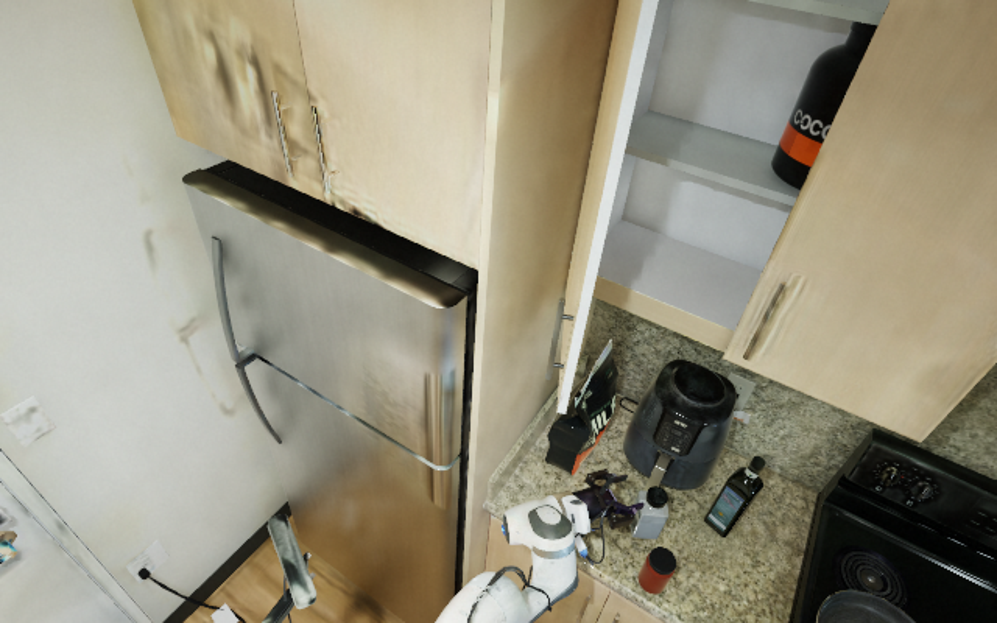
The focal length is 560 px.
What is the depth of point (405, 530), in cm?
162.9
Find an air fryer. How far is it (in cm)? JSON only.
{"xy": [689, 397], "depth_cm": 152.3}
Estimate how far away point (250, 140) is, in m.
1.173
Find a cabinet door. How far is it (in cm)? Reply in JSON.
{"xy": [639, 30], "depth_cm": 66.0}
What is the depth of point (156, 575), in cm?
194.7
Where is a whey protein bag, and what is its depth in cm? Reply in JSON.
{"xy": [569, 429], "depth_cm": 158.0}
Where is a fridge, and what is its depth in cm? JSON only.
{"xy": [282, 292], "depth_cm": 126.9}
